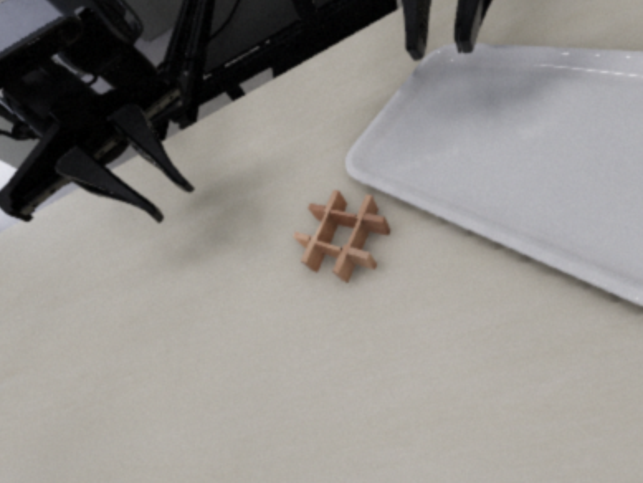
point (184, 386) z distance from camera: 11.0 in
distance from camera to point (478, 161): 10.0 in
point (437, 189) depth value: 10.2 in
distant one of point (544, 164), point (180, 149): point (180, 149)
depth of point (602, 66): 9.6 in
the notched wooden stick near (346, 268) distance to camera: 9.8 in
camera range to point (371, 328): 9.3 in
